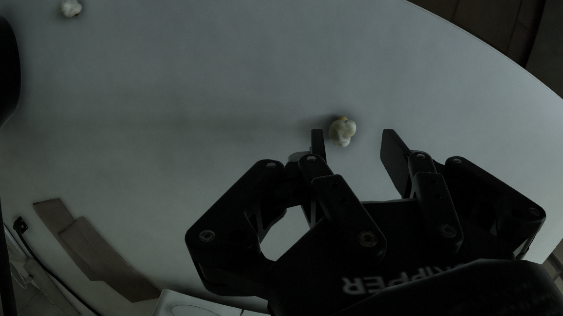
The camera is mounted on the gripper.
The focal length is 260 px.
Question: how much further does the gripper need to advance to be level with the flat brown rectangle at x=106, y=256
Answer in metres.
Answer: 0.029 m

Question: i need the depth for point x=157, y=216
Answer in metres.
Answer: 0.233 m

Question: Is point x=347, y=93 less than 0.02 m from the gripper's fingertips?
Answer: no

Question: How far forward of the tool tip is point x=374, y=78, along the tool axis? Answer in metres.
Answer: 0.032 m

